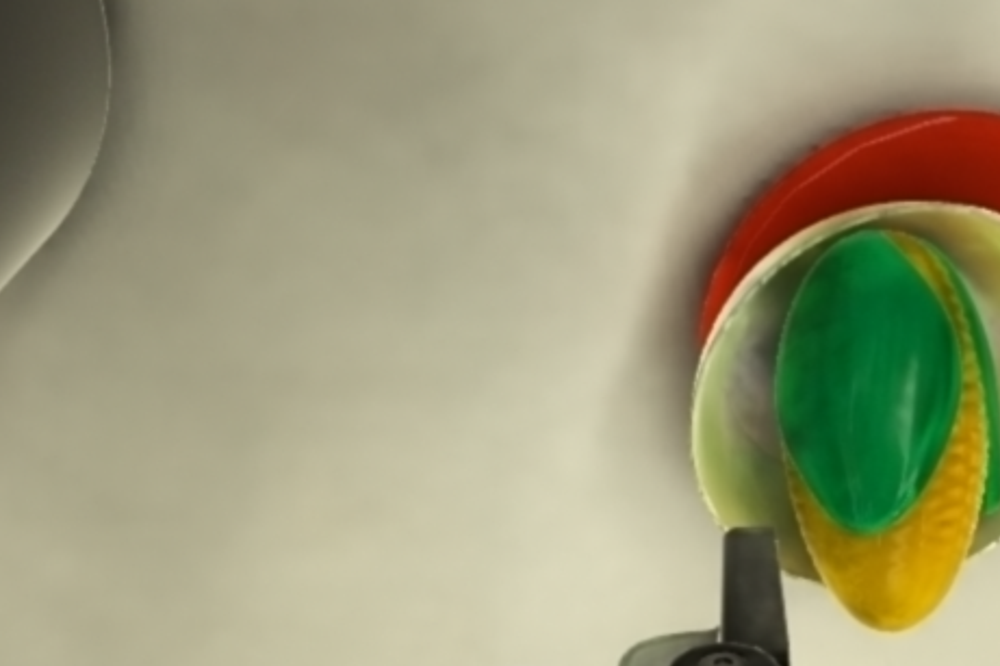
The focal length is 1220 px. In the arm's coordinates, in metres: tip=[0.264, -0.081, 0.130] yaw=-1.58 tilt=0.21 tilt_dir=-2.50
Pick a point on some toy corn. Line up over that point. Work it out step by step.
Toy corn: pixel (860, 372)
Going straight down, the gripper lands at: (857, 417)
Offset right in the picture ≈ 0.001 m
Offset up in the picture ≈ 0.007 m
Picture right, in the arm's axes = (cos(yaw), sin(yaw)) = (cos(-1.58), sin(-1.58)) = (-0.009, -1.000)
Picture up, in the arm's axes = (-sin(yaw), cos(yaw)) = (1.000, -0.009)
Move = offset right * picture right + offset up * picture up = 0.001 * (-0.009, -1.000) + 0.007 * (1.000, -0.009) = (0.007, -0.001) m
Goal = tip + move = (0.264, -0.081) + (0.007, -0.001) = (0.271, -0.082) m
Length of the move = sqrt(0.007^2 + (-0.001)^2) = 0.007 m
Lined up already (within 0.02 m)? 0.007 < 0.02, so yes
